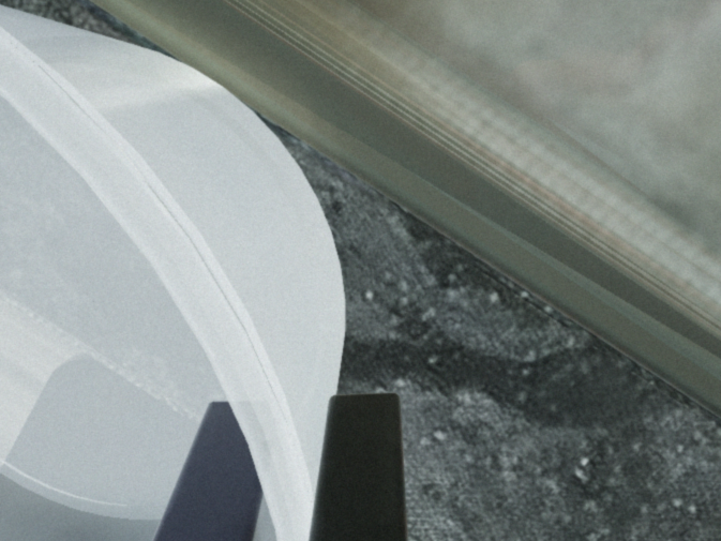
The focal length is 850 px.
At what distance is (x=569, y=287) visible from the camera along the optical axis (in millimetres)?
261

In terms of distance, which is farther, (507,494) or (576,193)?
(576,193)

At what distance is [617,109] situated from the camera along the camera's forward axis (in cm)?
35.0

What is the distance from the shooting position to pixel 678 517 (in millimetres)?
241

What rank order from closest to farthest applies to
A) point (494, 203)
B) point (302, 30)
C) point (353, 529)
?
point (353, 529) < point (494, 203) < point (302, 30)

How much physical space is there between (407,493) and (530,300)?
0.069 m

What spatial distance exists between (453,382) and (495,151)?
0.144 meters

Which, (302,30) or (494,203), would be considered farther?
(302,30)

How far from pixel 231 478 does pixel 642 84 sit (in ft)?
1.057

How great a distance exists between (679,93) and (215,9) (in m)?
0.187

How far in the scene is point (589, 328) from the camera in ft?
0.769

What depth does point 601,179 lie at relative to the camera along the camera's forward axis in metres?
0.358

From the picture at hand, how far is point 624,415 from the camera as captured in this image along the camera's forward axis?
234 mm

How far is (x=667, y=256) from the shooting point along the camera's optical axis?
0.359m

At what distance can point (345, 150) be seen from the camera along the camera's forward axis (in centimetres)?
24.5

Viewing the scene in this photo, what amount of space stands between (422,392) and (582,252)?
4.36 inches

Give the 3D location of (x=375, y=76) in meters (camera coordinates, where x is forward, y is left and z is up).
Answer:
(0.350, -0.006, 0.079)

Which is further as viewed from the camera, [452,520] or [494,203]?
[494,203]

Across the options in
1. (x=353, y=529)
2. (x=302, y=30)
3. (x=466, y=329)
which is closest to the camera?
(x=353, y=529)

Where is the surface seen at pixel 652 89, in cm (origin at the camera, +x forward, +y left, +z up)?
(34.8, -11.9, 7.4)

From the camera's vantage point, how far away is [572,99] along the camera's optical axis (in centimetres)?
35.1

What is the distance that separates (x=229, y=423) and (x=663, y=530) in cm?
20.3

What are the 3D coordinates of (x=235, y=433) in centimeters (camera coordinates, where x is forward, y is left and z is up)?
(7.3, 1.1, -1.4)
